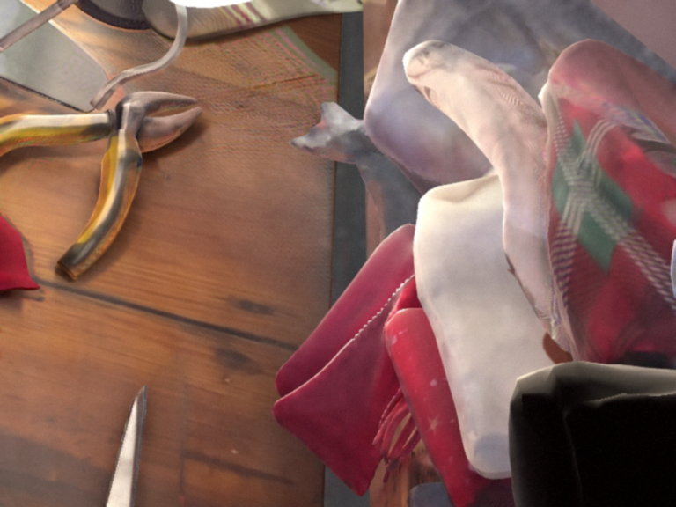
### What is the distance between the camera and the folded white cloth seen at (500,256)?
Around 0.846 metres.

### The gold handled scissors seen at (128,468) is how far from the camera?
Around 1.000 metres.

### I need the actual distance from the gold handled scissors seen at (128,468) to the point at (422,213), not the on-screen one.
Around 0.224 metres.

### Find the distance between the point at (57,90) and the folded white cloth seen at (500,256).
Around 0.381 metres.

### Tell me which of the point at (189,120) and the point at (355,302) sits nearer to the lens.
The point at (355,302).

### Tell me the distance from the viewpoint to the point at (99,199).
Around 1.111 metres.

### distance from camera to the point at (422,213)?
Around 0.875 metres.

